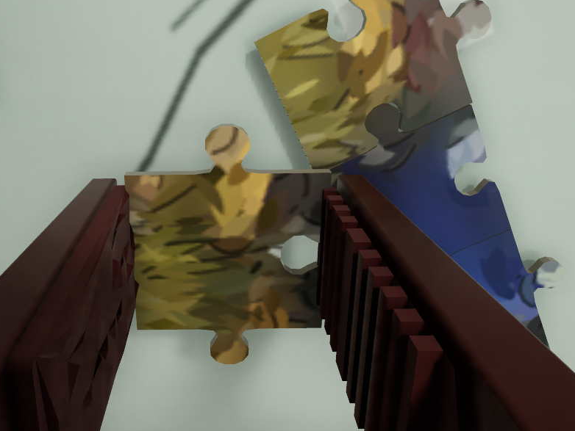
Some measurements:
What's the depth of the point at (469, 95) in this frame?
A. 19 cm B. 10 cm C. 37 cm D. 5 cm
B
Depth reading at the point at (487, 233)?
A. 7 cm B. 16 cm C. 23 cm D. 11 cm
D
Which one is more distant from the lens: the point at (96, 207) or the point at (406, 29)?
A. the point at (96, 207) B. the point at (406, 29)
B
